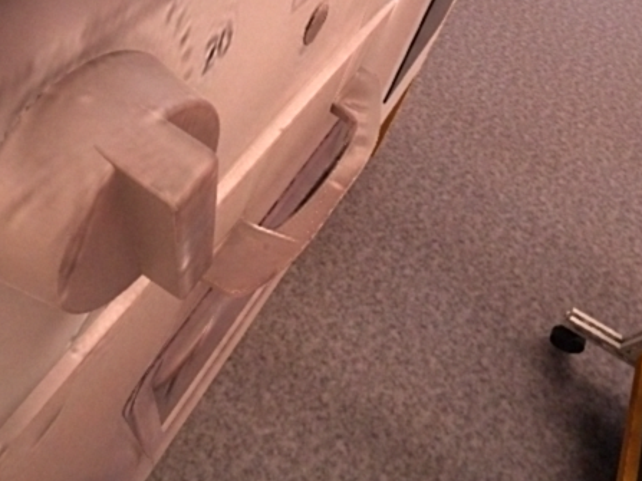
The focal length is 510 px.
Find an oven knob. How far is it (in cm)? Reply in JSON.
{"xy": [132, 198], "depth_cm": 6.7}
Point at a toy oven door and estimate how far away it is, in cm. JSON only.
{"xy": [20, 478], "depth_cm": 12.3}
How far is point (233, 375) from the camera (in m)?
0.623
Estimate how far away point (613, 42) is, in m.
1.125
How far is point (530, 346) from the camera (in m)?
0.697
